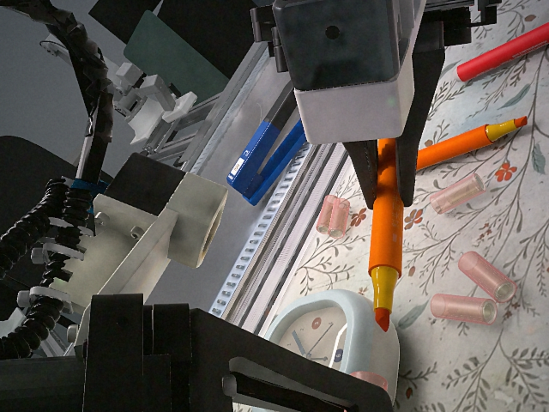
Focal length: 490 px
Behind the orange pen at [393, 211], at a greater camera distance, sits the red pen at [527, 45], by 14.4 cm.
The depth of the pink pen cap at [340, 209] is 43.9 cm.
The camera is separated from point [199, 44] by 139.8 cm.
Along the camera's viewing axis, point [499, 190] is 33.3 cm out.
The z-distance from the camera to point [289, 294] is 44.8 cm.
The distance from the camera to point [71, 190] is 19.7 cm.
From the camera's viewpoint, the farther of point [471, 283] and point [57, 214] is point [471, 283].
